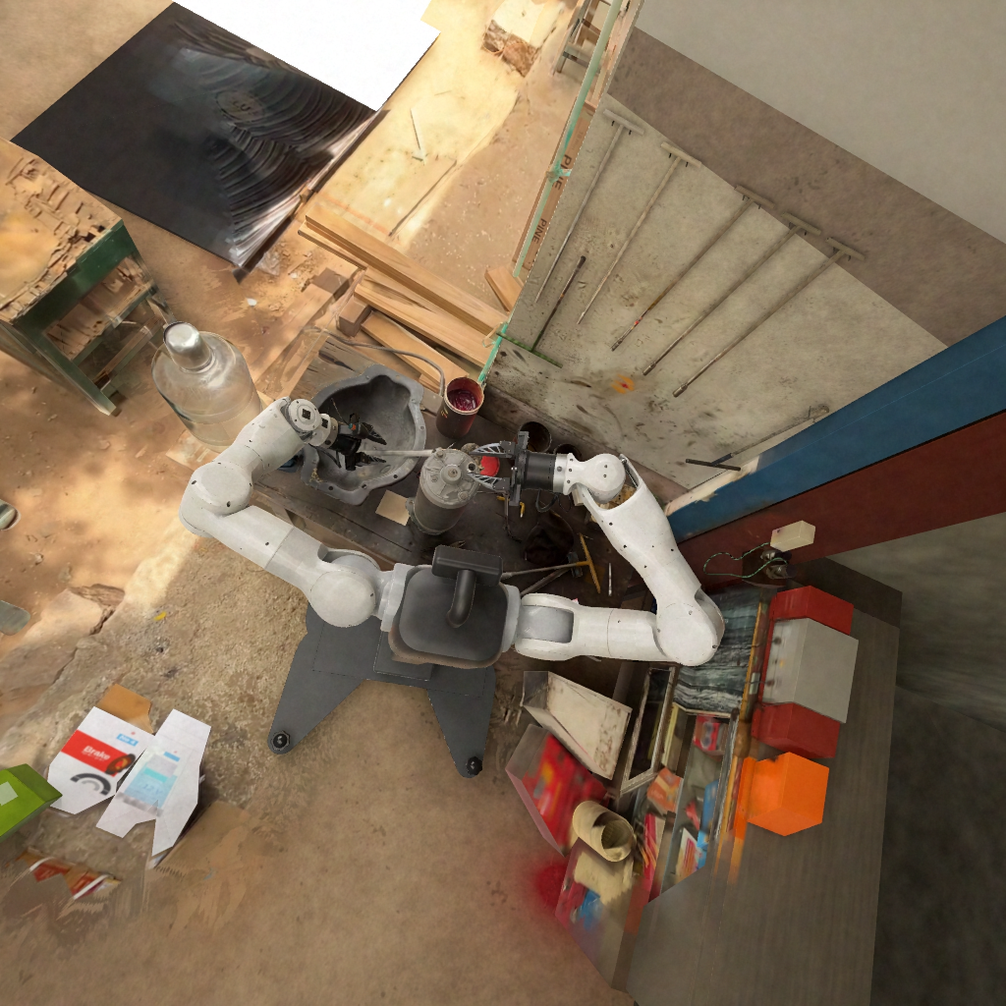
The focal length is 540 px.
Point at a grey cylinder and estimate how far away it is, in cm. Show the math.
Position in the image: (445, 476)
Endpoints: (420, 473), (471, 499)
Span in the image = sqrt((471 - 420)**2 + (499 - 473)**2) = 57 px
True span ~ 12.7 cm
Depth = focal length * true span / span in the image = 540 * 12.7 / 57 = 120.3 cm
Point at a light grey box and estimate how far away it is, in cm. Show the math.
Position in the image: (820, 651)
Endpoints: (804, 707), (818, 622)
Span in the image = sqrt((818 - 804)**2 + (707 - 622)**2) = 86 px
True span ~ 23.3 cm
Depth = focal length * true span / span in the image = 540 * 23.3 / 86 = 146.3 cm
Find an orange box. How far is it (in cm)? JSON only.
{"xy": [786, 809], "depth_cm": 134.3}
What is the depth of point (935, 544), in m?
1.46
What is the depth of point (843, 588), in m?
1.72
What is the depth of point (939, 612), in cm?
180.3
